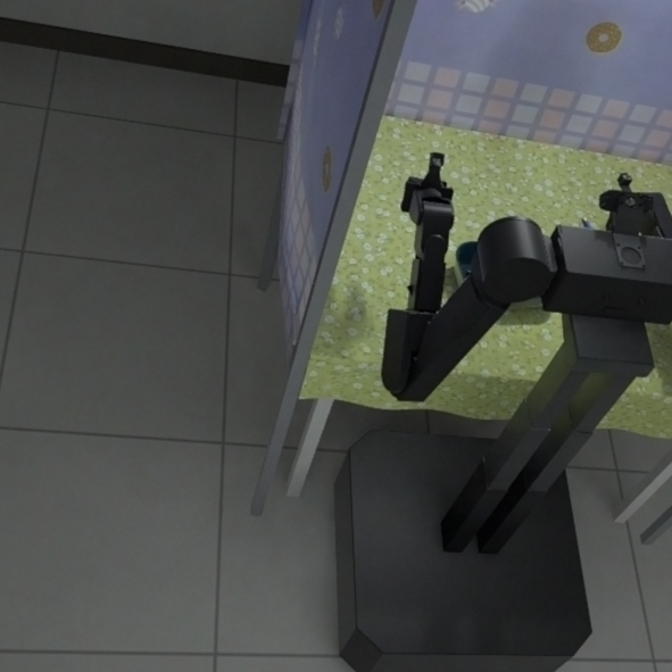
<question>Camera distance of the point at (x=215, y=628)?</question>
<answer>2.50m.</answer>
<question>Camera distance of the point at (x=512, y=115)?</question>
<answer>2.61m.</answer>
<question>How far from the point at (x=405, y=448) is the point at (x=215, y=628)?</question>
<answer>0.66m.</answer>
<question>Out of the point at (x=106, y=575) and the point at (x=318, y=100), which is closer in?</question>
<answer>The point at (x=318, y=100).</answer>
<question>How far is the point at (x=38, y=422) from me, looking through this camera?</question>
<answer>2.74m.</answer>
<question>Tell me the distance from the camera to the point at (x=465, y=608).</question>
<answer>2.39m.</answer>
